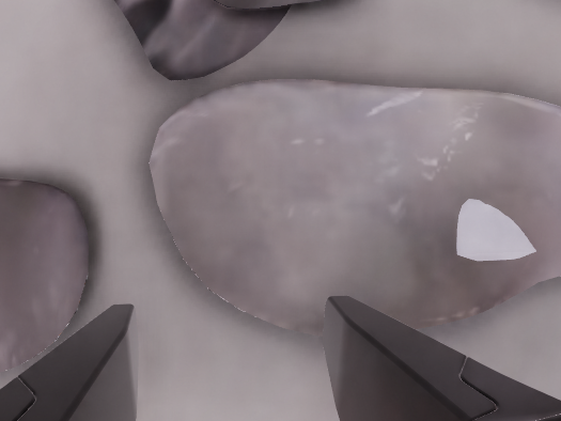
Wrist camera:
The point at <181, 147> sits 5.4 inches from the camera.
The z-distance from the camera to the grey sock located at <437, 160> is 5.8 inches.
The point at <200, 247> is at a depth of 5.5 inches.
